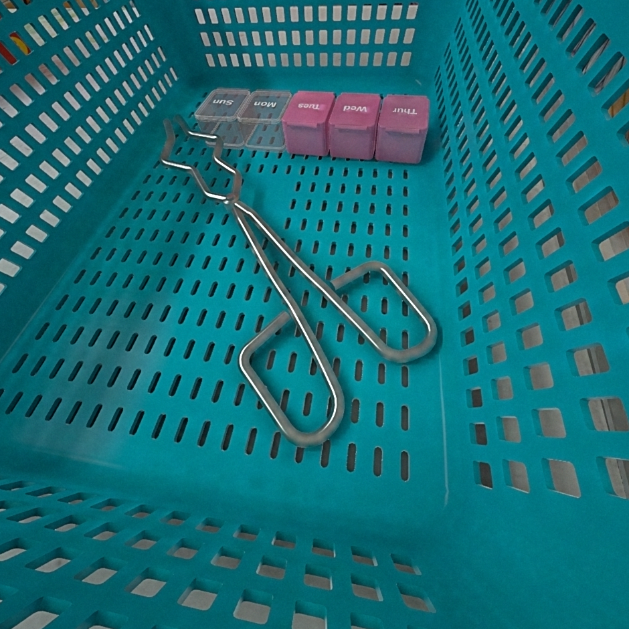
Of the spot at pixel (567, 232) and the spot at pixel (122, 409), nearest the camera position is the spot at pixel (567, 232).
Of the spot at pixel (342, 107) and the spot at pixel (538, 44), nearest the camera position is the spot at pixel (538, 44).
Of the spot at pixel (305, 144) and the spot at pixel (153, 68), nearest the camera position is the spot at pixel (305, 144).
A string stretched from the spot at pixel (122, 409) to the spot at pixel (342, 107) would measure 19.3 cm.
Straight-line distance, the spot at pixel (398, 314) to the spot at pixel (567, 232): 6.9 cm.
